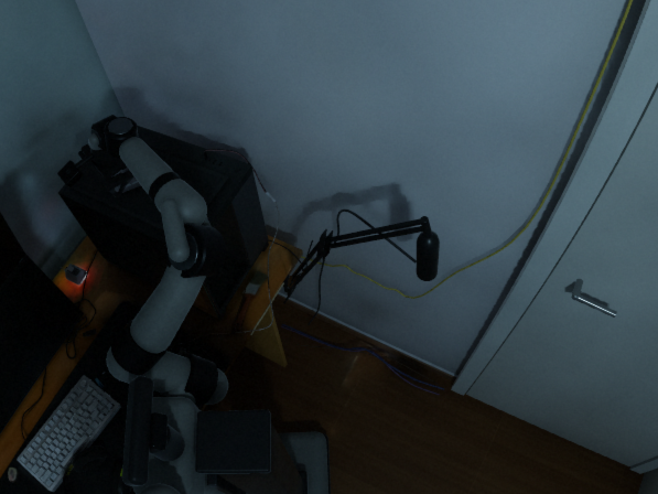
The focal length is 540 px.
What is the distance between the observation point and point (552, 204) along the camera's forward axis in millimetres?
1107

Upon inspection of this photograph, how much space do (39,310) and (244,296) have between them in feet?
1.913

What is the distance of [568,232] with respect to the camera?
1.071m

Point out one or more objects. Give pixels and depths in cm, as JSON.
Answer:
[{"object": "black headphones", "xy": [92, 455], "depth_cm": 121.0}, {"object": "white keyboard", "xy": [84, 410], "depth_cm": 131.4}, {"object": "black monitor", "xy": [18, 331], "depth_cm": 125.3}, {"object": "computer case", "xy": [244, 242], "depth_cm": 143.4}]

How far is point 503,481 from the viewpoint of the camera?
6.234 feet

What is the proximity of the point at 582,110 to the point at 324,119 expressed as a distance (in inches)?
23.83

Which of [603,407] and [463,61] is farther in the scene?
[603,407]

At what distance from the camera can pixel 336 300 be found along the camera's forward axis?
2.078 meters

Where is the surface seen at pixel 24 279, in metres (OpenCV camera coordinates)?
(-0.779, 0.084, 1.228)

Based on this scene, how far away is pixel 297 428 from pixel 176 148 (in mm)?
1229

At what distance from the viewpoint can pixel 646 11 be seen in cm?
62.6

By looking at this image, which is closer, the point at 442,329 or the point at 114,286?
the point at 114,286

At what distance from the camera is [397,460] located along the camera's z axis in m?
1.964

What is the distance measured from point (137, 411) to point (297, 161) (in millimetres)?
865

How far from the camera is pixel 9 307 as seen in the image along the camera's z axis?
1203mm

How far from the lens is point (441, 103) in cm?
104.3

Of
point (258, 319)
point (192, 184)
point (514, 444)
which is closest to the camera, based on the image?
point (192, 184)

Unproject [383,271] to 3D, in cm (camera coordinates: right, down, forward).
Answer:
(17.3, 7.9, 171.8)
